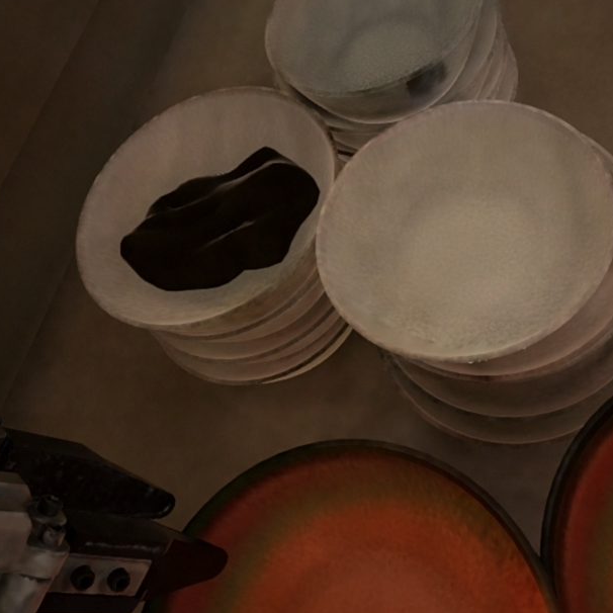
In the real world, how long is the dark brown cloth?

About 97 millimetres, I think.

